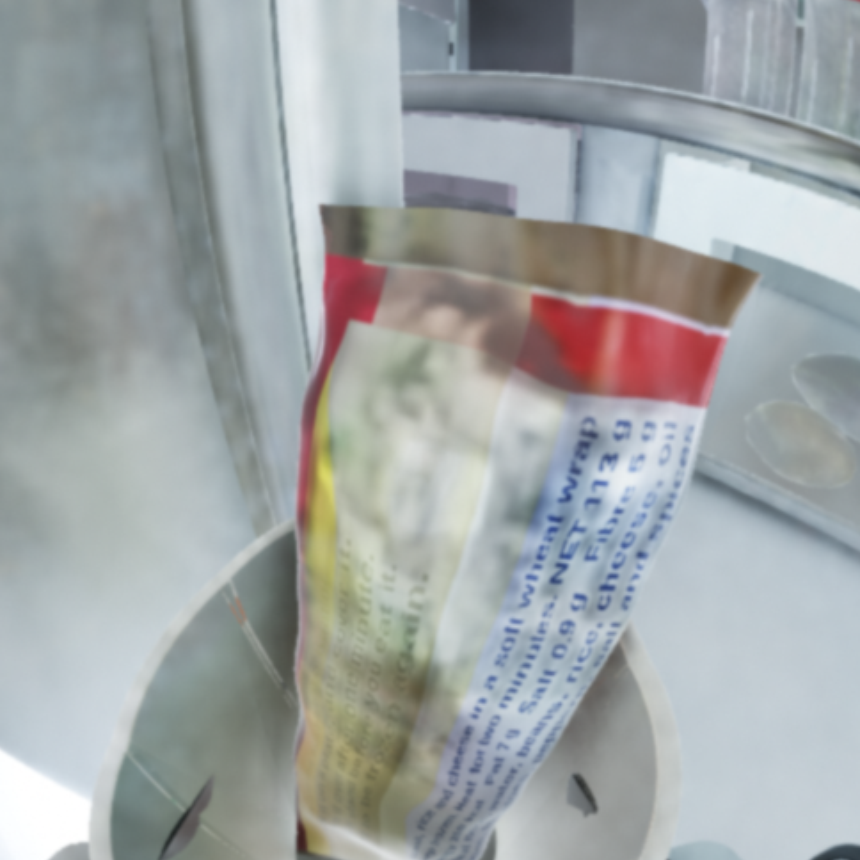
[request] If the hand keeps moving straight where it points, how far until the fingertips are level with the water bottle at (846, 86) in millimetres?
[reply] 59 millimeters.
[request] Lateral offset direction of the water bottle at (846, 86) relative to the TCP: left or right?
[reply] Right.
[request] Approach-axis distance from fingertips to the point at (811, 798), please. (Unit: millimetres)
[reply] 35 millimeters.
[request] How far laterally do the gripper fingers have to travel to be aligned with the point at (811, 798) in millimetres?
[reply] Right: 162 millimeters.
